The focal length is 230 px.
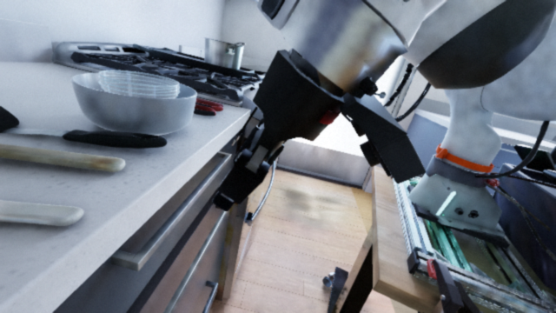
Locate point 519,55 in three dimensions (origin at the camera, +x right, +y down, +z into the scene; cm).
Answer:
(19.8, -8.3, 18.4)

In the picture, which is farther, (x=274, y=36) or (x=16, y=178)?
(x=274, y=36)

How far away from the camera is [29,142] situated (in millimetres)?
278

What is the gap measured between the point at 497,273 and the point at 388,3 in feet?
2.24

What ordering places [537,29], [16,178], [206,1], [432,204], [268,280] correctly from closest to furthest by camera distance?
[537,29] → [16,178] → [432,204] → [268,280] → [206,1]

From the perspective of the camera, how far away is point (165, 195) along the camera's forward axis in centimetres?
27.9

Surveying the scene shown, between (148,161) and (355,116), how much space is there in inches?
10.30

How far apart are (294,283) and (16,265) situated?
124.0 centimetres

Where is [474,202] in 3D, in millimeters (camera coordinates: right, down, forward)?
(487, 113, 558)

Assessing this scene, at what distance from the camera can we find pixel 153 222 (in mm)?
318

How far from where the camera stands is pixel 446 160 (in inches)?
22.63

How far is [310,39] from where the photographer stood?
15.1 centimetres

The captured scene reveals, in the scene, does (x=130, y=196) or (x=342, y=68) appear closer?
(x=342, y=68)

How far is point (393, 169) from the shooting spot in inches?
6.44

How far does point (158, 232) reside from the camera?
288mm

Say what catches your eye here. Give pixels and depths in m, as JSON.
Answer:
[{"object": "black spatula", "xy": [108, 139], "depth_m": 0.297}, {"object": "wooden utensil", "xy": [111, 163], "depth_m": 0.254}]

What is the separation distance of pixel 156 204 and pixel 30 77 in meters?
0.54

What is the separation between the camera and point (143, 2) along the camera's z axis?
3.324 ft
